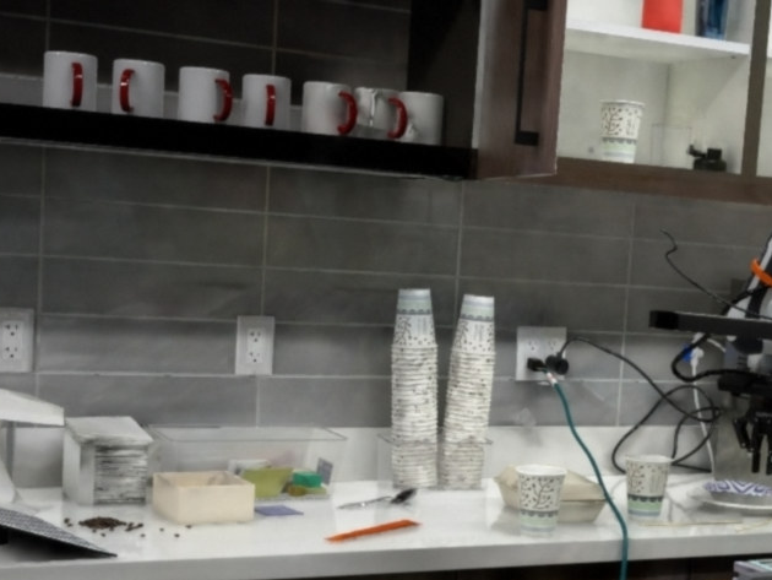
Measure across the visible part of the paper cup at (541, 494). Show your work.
True span ≈ 13.4 cm
Opposite edges: (541, 465), (541, 538)
Span in pixels = 538 − 465 = 73 px
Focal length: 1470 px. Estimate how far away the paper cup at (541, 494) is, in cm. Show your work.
Distance from the camera = focal length × true span ÷ span in pixels = 1470 × 13.4 ÷ 73 = 269.8 cm
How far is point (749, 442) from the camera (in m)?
2.766
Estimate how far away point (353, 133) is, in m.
2.666
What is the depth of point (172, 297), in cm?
273.7
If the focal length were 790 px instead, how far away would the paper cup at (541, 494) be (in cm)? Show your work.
Distance from the camera = focal length × true span ÷ span in pixels = 790 × 13.4 ÷ 73 = 145.0 cm
